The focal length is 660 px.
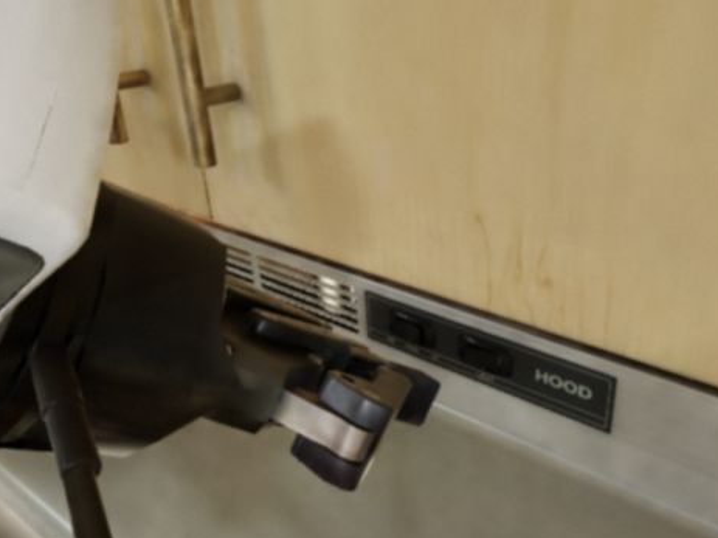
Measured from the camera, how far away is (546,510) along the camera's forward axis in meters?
0.30

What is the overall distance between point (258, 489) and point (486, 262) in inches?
6.81

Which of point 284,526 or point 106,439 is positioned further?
point 284,526

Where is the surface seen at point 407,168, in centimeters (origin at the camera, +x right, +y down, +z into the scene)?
(2.4, -4.8, 31.9)

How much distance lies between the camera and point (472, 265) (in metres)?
0.31

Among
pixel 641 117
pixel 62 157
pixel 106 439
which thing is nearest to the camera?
pixel 62 157

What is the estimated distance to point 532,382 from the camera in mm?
307

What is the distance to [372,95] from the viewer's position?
317mm

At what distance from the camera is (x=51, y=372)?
0.14 m

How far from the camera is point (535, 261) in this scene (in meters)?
0.29

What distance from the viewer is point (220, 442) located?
0.39 m

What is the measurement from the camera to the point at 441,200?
311 millimetres

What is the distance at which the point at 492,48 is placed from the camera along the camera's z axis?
264 millimetres

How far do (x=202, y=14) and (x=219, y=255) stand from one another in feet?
0.78

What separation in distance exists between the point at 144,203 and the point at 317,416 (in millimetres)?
76

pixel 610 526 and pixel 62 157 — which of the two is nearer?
pixel 62 157

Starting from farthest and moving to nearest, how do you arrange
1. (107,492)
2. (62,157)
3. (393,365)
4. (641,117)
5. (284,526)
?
1. (107,492)
2. (284,526)
3. (393,365)
4. (641,117)
5. (62,157)

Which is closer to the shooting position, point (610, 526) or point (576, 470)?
point (610, 526)

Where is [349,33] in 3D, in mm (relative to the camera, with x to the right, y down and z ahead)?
(-4, -110, 313)

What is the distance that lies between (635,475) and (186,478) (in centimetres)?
23.9

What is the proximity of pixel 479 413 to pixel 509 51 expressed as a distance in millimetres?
181

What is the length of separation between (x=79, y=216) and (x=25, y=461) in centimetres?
38.6

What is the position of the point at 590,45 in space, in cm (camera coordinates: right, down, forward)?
(8.5, -8.2, 23.6)
